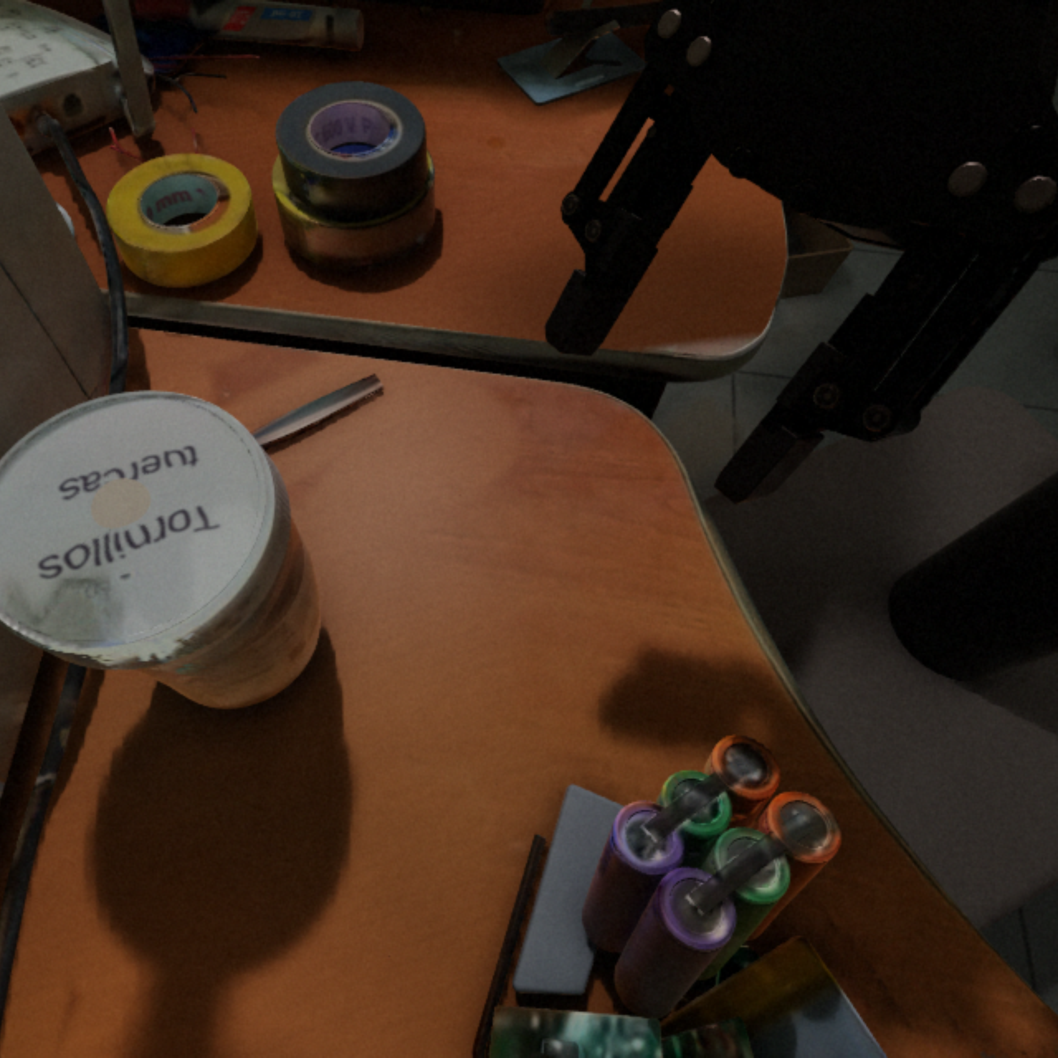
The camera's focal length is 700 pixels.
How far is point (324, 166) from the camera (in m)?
0.302
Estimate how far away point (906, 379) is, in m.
0.129
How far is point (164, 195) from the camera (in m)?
0.339
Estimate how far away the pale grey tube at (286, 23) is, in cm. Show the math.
Real span ~ 10.1 cm
Opposite edges: (186, 15), (363, 30)
Span in pixels = sqrt((363 - 186)**2 + (30 - 15)**2) = 178 px
Distance = focal length * real span / span in pixels = 700 * 10.1 / 178 = 39.7 cm
